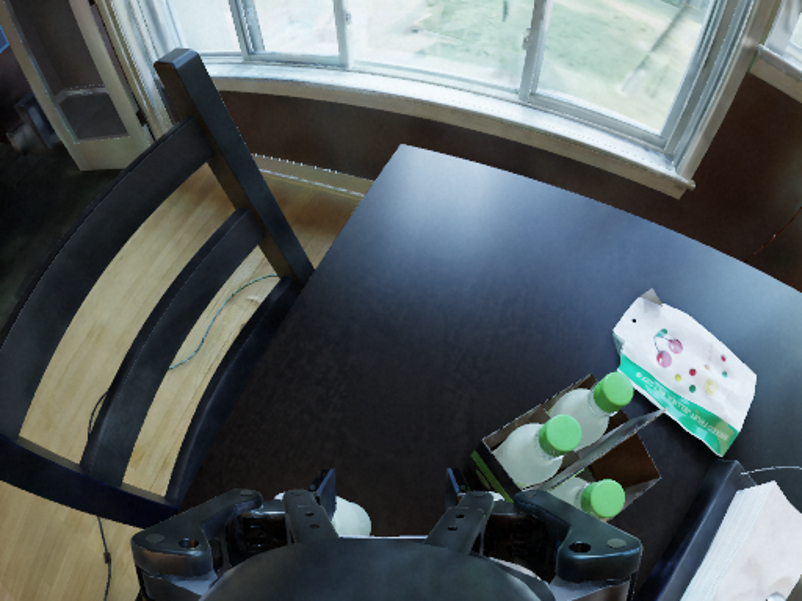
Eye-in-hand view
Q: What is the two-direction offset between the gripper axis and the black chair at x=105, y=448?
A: left: 273 millimetres / down: 36 millimetres
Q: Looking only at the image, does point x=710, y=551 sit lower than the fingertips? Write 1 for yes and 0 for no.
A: 1
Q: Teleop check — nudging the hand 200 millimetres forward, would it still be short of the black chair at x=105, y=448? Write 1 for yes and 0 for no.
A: 0
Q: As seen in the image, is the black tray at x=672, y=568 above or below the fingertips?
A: below
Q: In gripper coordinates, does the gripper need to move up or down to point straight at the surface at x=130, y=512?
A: down
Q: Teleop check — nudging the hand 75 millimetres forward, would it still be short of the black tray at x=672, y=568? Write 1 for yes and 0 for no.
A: 1
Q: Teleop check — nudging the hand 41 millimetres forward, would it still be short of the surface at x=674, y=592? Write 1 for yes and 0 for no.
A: 1
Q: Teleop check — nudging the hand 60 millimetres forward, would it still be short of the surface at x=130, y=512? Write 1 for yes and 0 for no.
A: 1
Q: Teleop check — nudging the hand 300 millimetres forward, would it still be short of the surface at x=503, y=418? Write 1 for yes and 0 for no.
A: 0
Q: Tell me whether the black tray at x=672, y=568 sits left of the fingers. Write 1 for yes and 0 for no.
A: 0
